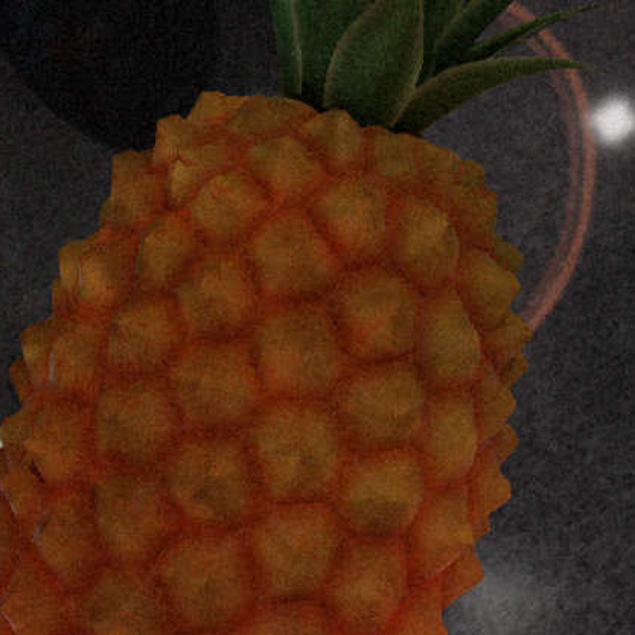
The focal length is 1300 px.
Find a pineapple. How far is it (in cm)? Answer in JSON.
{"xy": [312, 472], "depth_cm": 21.1}
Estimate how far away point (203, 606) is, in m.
0.214
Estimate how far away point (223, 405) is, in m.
0.211
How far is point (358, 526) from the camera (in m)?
0.218
